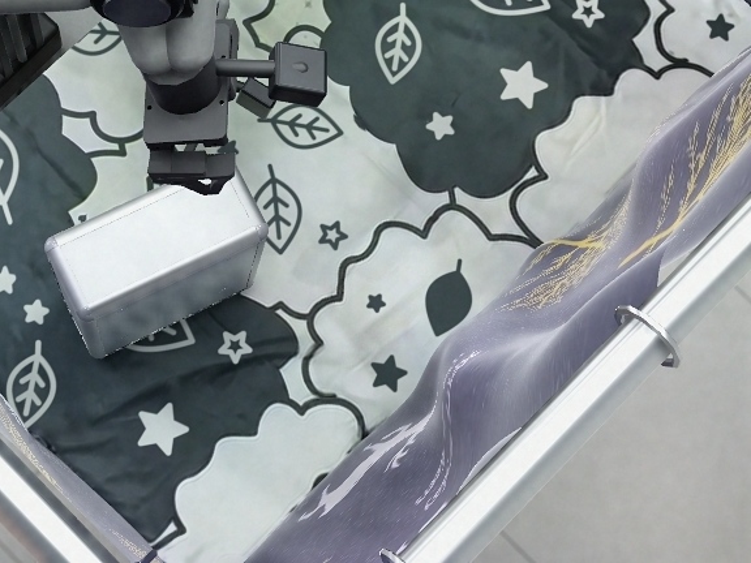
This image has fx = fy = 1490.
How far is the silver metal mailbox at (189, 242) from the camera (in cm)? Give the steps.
True span ≈ 21.7 cm
Edges: (65, 302), (259, 210)
Span in the image = √((259 - 65)² + (302 - 210)²) = 215 px
Depth = focal length × true span / span in the image = 1490 × 21.7 / 215 = 150.4 cm
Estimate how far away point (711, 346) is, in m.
2.57
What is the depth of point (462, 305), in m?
1.80
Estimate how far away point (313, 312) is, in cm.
178.7
